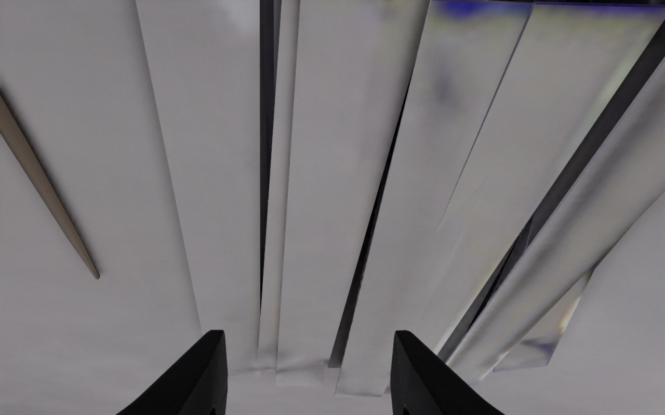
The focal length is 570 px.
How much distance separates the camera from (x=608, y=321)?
1.071 ft

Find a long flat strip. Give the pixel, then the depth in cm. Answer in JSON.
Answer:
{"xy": [634, 177], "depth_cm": 16.6}

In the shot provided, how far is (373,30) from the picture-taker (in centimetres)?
13.6

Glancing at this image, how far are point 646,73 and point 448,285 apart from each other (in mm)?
115

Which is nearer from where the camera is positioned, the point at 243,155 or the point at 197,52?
the point at 197,52

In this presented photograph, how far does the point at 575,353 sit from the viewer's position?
36.4cm

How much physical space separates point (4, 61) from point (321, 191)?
104 millimetres

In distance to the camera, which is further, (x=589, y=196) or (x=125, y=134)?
(x=125, y=134)

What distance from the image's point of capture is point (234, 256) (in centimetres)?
24.6

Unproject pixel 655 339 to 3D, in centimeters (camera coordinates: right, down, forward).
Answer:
(19.8, 8.1, 34.8)

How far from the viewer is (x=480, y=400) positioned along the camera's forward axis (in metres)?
0.081

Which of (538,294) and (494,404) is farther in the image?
(494,404)

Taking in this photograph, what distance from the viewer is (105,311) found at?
1.009ft

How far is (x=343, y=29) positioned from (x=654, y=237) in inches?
7.65

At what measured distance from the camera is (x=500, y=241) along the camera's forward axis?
207mm

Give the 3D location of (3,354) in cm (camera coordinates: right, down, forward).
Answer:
(-20.4, 9.1, 35.3)

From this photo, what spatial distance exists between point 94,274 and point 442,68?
0.202 meters

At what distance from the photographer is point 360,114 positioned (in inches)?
6.29
